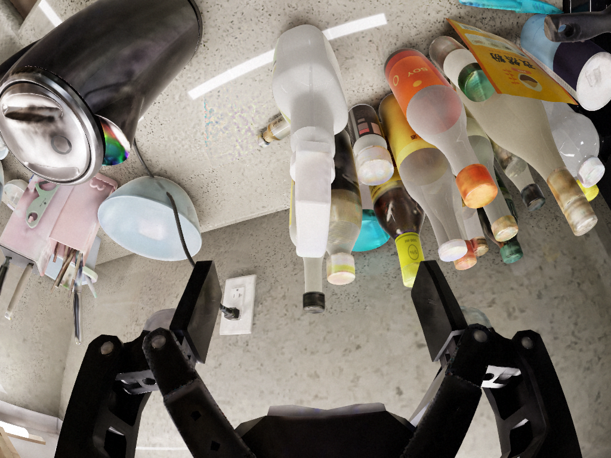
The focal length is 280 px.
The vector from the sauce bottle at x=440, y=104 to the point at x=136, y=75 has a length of 273 mm.
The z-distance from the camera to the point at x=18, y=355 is 481 mm.
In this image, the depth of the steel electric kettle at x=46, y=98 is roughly 119 mm.
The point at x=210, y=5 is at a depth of 264 mm.
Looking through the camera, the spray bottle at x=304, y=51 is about 233 mm away.
